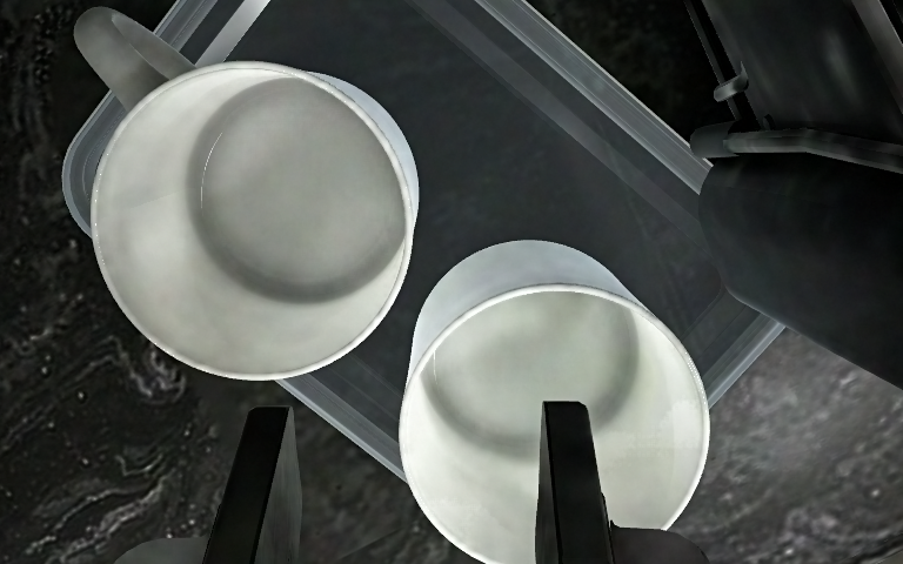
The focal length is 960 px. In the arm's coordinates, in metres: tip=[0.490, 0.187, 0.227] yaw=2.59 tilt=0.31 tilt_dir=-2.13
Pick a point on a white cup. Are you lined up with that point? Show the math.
White cup: pixel (246, 168)
Where the gripper would land: (435, 260)
Error right in the picture ≈ -0.062 m
Error up in the picture ≈ 0.031 m
Picture right, in the arm's axes = (cos(yaw), sin(yaw)) = (cos(2.59), sin(2.59)) = (-0.852, 0.524)
Picture up, in the arm's axes = (-sin(yaw), cos(yaw)) = (-0.524, -0.852)
Move = error right · picture right + error up · picture up = -0.062 · (-0.852, 0.524) + 0.031 · (-0.524, -0.852) = (0.037, -0.059) m
Target = tip + move = (0.490, 0.187) + (0.037, -0.059) = (0.527, 0.128) m
Length of the move = √(0.037² + (-0.059)²) = 0.070 m
Lined up (within 0.02 m)? 0.070 ≥ 0.02, so no
